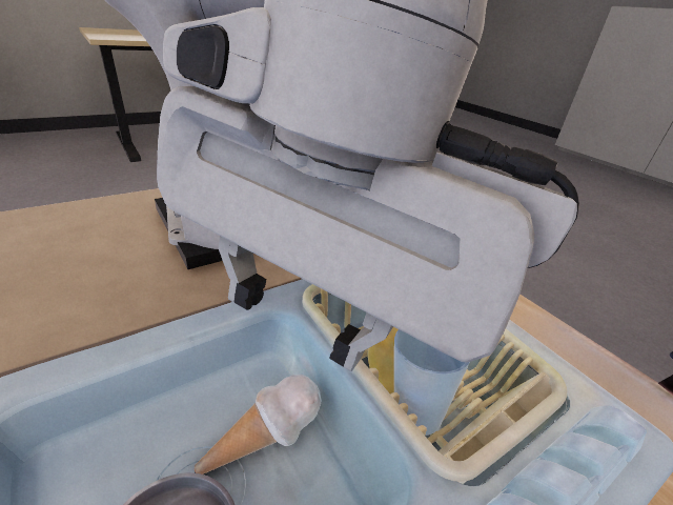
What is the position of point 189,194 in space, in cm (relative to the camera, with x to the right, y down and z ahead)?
(-8.2, -3.3, 20.6)

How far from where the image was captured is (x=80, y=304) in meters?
0.446

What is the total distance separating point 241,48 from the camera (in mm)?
144

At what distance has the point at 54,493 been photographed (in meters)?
0.233

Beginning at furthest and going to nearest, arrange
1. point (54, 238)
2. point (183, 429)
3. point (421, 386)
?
point (54, 238), point (183, 429), point (421, 386)

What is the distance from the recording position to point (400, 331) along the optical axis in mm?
247

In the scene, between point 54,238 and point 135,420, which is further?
point 54,238

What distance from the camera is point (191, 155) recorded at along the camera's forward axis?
197 mm

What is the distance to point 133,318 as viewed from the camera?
1.427 ft

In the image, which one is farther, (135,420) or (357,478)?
(135,420)

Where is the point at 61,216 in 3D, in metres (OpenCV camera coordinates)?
(-0.456, -0.060, 0.611)

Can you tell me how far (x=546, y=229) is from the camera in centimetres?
14.4

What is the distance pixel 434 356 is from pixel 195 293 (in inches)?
13.19

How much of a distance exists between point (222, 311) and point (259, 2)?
1.059 feet

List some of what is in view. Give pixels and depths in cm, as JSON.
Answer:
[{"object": "toy ice cream cone", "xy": [292, 402], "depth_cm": 25.2}, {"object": "yellow dish rack", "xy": [524, 404], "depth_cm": 28.6}]

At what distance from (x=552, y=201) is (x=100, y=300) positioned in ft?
1.625

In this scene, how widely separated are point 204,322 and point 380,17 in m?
0.248

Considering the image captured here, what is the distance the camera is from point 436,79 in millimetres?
130
